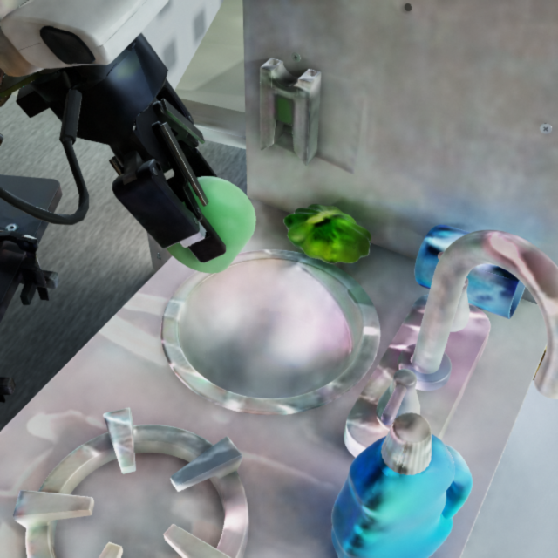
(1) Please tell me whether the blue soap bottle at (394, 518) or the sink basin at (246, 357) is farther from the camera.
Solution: sink basin
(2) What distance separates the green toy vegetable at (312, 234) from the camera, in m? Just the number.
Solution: 0.613
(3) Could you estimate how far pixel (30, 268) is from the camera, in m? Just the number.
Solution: 1.205
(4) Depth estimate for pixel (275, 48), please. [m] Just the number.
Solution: 0.575
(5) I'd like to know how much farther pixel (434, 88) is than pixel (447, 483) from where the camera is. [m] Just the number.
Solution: 0.143
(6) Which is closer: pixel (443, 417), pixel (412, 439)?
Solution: pixel (412, 439)
